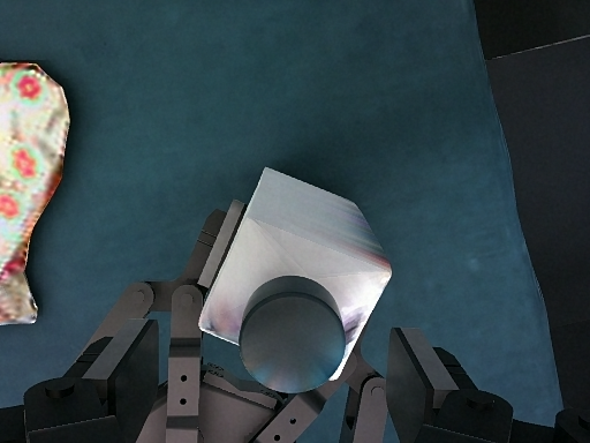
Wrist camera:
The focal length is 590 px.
### If you stretched a string from point (27, 318) straight to point (477, 423), how long would it be, in metres?
0.327m

### Of the two, point (93, 382) and point (187, 272), which one is farther back?
Point (187, 272)

### Which is the more faraway one, point (330, 383) or point (27, 318)?
Point (27, 318)

### From where this photo was taken, how far away is point (522, 160), in metres?
0.939m

### For this image, determine the depth of point (520, 432). Use metres.
0.108m

### depth of point (477, 423)
Use metres.
0.101m

